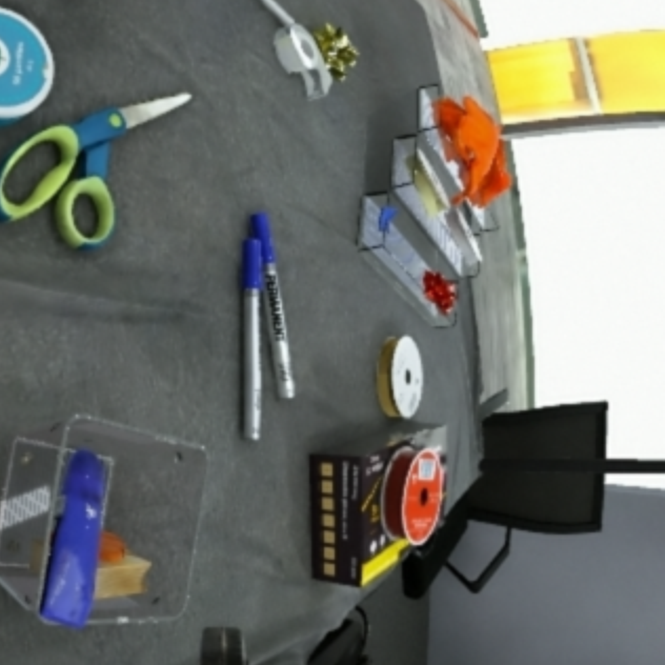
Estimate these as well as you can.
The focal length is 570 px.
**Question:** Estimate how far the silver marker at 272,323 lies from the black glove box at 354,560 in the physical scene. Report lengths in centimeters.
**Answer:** 23.8 cm

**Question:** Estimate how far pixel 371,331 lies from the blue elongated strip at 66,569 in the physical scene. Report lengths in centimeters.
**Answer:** 48.9 cm

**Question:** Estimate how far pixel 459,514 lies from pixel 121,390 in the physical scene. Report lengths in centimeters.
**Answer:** 165.3 cm

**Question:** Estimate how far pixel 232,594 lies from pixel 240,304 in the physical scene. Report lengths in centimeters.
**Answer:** 24.2 cm

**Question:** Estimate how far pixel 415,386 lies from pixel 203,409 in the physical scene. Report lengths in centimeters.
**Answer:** 36.9 cm

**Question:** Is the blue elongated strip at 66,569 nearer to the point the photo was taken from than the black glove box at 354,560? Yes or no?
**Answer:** yes

